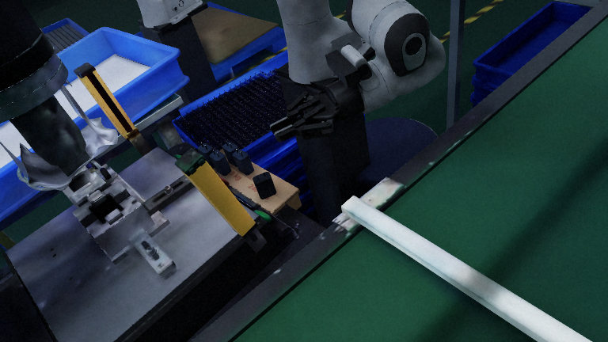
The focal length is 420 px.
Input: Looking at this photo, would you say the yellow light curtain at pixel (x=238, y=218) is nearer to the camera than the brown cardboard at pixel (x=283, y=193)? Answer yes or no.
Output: Yes.
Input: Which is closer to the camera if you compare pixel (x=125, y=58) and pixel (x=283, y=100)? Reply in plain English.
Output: It looks like pixel (x=125, y=58) is nearer.
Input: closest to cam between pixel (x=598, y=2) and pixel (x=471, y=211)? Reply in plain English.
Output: Pretty sure it's pixel (x=471, y=211).
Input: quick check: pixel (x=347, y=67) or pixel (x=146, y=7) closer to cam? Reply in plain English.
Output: Should be pixel (x=347, y=67).
